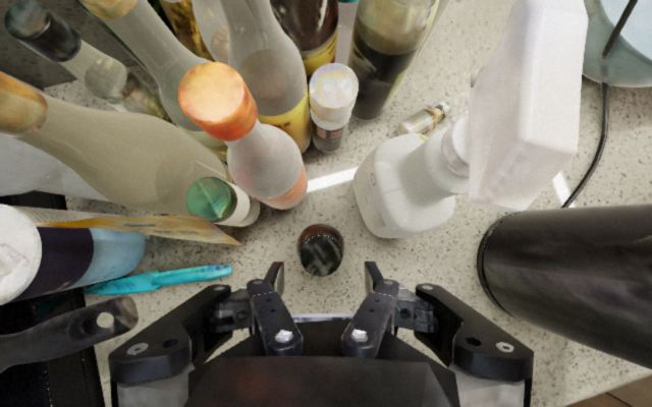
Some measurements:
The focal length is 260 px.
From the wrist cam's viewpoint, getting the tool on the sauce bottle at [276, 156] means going up.
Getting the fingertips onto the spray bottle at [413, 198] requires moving 0.070 m to the right, 0.051 m up and 0.024 m forward.
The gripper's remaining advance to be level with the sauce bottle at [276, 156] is 0.018 m.
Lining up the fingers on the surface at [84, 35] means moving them 0.284 m to the left and 0.234 m up.
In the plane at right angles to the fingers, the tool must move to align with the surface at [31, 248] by 0.239 m to the left and 0.010 m up.
